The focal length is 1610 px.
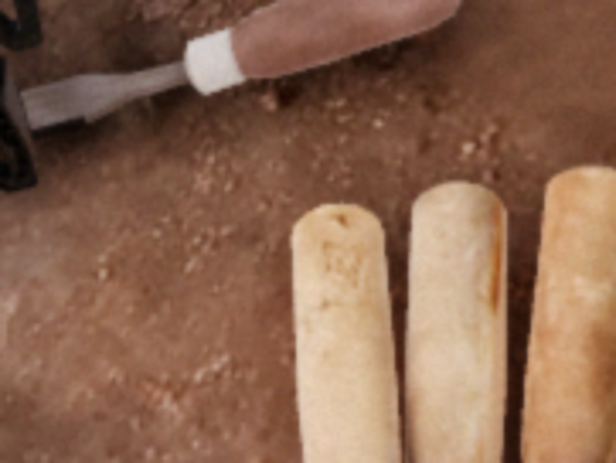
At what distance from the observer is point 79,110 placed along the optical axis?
0.631 meters

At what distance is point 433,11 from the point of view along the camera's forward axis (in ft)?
1.940

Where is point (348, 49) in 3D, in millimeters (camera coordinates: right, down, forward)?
(15, -67, 603)

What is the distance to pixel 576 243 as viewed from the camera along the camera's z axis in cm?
51.0

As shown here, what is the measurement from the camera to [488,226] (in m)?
0.523

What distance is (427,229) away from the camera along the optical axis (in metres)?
0.524

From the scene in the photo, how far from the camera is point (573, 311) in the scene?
1.631 ft

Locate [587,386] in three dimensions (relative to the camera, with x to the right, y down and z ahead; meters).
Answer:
(0.083, 0.046, 0.484)

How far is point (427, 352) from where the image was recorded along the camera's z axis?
0.494m

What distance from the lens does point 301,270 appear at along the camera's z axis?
0.529 metres

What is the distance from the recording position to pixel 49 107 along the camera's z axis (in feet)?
2.093
